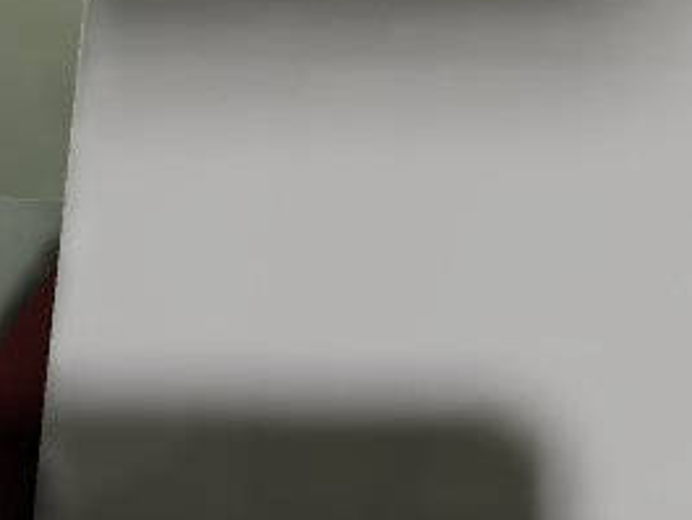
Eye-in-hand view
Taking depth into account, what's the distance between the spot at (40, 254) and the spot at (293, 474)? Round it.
2cm
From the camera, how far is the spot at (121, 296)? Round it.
5cm
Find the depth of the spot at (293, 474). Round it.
5cm
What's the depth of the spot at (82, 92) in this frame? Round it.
6cm
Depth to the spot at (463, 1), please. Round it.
6cm
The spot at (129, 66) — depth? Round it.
6cm
